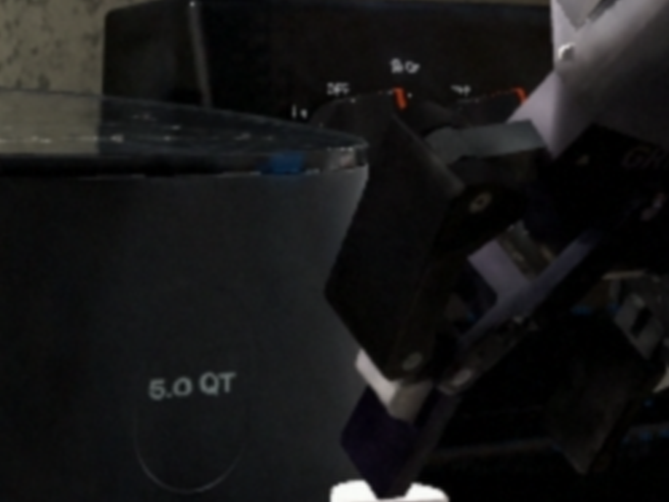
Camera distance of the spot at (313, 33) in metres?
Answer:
1.104
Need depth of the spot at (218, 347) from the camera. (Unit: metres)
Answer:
0.866
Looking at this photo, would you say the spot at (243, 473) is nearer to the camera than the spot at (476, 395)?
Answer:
Yes
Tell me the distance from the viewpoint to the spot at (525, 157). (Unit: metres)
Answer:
0.572
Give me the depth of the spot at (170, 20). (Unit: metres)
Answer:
1.075
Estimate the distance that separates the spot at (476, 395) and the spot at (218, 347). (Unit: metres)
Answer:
0.311
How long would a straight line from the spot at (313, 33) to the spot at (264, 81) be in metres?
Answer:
0.037
